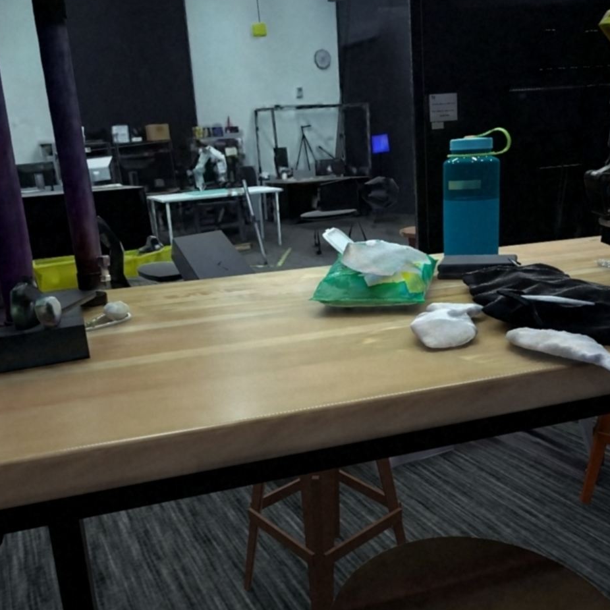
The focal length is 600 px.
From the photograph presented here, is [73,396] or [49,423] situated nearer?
[49,423]

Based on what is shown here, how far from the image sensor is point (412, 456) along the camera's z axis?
2.25 metres

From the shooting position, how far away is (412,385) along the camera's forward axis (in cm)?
52.2

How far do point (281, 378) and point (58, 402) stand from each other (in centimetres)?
19.9

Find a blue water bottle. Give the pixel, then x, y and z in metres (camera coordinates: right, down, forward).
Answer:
[471,228], at (0.273, -0.126, 0.979)

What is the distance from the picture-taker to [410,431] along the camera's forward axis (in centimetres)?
51.7

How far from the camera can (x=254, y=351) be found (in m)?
0.64

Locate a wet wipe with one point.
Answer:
[385,262]

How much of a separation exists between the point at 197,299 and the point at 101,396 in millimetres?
367

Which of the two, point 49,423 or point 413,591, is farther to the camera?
point 413,591

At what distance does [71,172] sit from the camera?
33.22 inches

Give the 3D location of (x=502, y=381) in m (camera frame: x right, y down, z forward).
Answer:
(0.176, 0.068, 0.532)

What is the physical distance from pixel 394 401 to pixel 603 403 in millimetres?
258

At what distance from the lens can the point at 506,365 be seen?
1.819 ft

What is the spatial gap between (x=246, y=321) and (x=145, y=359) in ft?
0.52

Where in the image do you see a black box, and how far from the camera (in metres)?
(42, 340), 0.627 metres

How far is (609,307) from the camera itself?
64.7 centimetres

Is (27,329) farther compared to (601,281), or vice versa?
(601,281)

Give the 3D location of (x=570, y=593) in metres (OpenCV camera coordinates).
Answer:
(0.314, 0.341, 0.712)

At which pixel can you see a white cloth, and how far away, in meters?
(452, 331), 0.618 meters

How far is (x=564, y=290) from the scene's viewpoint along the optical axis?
703 mm
